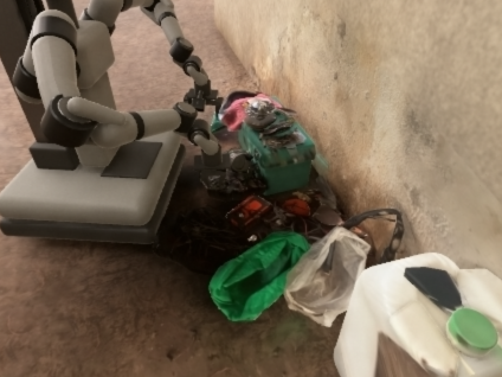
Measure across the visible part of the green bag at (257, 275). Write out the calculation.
Real size ≈ 33.3 cm
Endpoints: (219, 308), (303, 236)
Size in pixels = √((303 - 219)² + (308 - 236)²) = 111 px
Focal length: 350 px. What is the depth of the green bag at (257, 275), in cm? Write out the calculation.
Depth = focal length × real size / size in pixels = 350 × 33.3 / 111 = 105.0 cm
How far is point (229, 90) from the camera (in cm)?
206.4
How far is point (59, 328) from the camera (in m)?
0.937
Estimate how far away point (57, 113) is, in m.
0.634
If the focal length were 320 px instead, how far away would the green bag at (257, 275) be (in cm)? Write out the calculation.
Depth = focal length × real size / size in pixels = 320 × 33.3 / 111 = 96.0 cm
